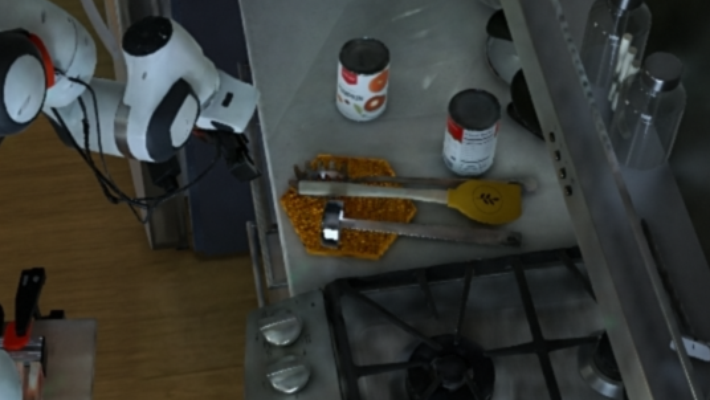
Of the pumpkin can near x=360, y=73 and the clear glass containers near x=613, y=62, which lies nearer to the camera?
clear glass containers

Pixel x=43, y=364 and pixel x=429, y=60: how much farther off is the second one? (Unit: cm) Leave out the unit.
34

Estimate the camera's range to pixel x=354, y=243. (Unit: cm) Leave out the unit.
203

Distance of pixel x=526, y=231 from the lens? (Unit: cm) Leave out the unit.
206

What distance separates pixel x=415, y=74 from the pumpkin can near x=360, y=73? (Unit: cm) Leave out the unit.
17

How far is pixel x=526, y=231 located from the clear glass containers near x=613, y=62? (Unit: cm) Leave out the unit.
94

